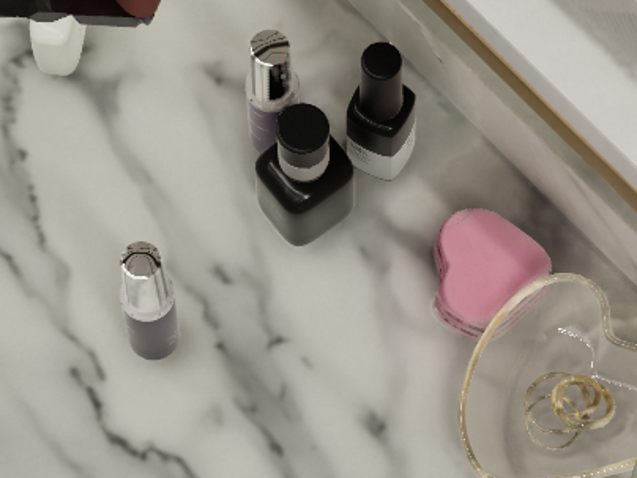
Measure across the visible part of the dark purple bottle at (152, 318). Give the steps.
Real size: about 2.0 cm
Opposite edges: (124, 322), (177, 315)
Apparent size = sqrt((177 - 124)^2 + (322 - 315)^2) = 53 px
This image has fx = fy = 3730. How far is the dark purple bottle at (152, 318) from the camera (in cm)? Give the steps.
Depth = focal length * real size / apparent size = 3730 * 2.0 / 53 = 140.8 cm
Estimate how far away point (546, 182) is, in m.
1.41
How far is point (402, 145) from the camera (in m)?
1.40
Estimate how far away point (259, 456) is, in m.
1.39
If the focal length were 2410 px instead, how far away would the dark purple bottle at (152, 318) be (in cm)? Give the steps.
Depth = focal length * real size / apparent size = 2410 * 2.0 / 53 = 90.9 cm
